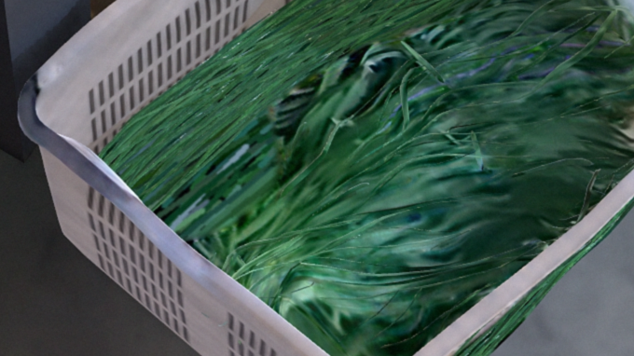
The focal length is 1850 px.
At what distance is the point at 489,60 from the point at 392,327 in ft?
1.153

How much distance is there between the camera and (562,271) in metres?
1.885

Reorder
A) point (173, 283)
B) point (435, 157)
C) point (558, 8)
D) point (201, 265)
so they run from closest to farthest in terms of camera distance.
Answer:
point (201, 265), point (173, 283), point (435, 157), point (558, 8)

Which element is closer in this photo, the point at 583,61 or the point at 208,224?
the point at 208,224

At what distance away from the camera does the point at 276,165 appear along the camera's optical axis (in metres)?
1.904

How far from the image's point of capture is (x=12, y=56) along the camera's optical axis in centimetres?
188.6

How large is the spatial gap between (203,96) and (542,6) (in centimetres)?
40.9

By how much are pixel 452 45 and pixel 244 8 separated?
0.232m

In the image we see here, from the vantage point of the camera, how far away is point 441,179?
6.333ft

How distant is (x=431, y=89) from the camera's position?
1.988 m

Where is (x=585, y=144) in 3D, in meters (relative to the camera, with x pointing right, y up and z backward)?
(0.294, 0.036, -2.019)

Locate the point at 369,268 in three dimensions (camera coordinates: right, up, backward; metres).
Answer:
(0.053, -0.092, -1.864)

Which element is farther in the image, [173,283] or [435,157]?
[435,157]

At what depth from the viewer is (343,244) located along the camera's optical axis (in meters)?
1.863

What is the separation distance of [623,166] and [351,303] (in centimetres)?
36.5

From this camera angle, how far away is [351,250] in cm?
186.3

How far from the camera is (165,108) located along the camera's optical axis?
6.309 ft
